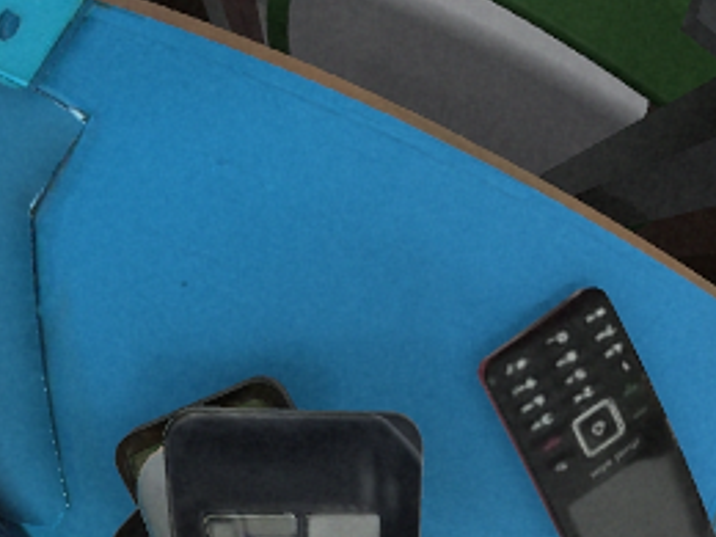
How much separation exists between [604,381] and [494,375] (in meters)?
0.039

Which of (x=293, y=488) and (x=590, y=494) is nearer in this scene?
(x=293, y=488)

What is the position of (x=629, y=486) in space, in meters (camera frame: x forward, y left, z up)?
(0.175, -0.095, -0.074)

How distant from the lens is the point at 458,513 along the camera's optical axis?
7.15 inches

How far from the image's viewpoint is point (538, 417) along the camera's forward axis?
17.4 centimetres

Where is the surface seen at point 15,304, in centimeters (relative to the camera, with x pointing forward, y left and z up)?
(17.5, 11.8, -1.2)

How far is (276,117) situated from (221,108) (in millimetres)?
19

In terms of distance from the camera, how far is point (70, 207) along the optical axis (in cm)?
17.8

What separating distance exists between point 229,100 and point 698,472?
0.221 meters

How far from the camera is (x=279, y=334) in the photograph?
18.1 cm

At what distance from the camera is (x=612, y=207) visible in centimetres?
45.7

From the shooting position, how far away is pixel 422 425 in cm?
18.2

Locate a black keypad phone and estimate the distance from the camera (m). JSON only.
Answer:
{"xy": [626, 530], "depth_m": 0.175}

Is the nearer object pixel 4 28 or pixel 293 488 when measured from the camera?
pixel 293 488

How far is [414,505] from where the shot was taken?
0.422 ft

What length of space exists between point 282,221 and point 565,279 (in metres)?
0.097

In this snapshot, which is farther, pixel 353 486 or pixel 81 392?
pixel 81 392

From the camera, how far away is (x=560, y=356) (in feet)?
0.576
